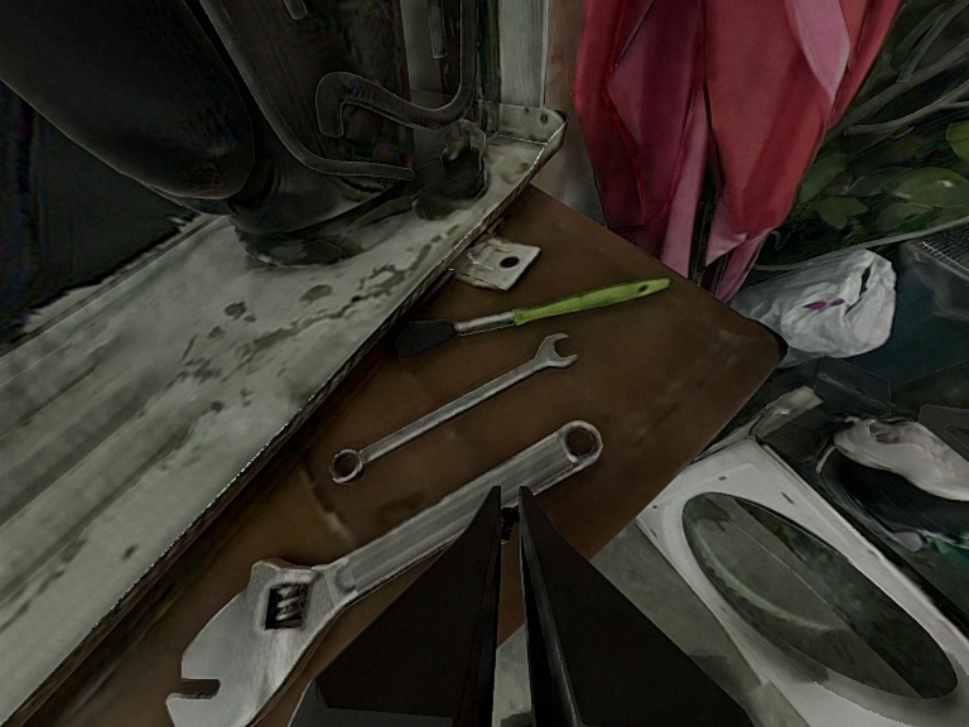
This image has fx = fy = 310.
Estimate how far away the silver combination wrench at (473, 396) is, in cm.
15.7
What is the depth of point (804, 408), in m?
0.640
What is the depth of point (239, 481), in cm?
12.0
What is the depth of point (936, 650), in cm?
75.7
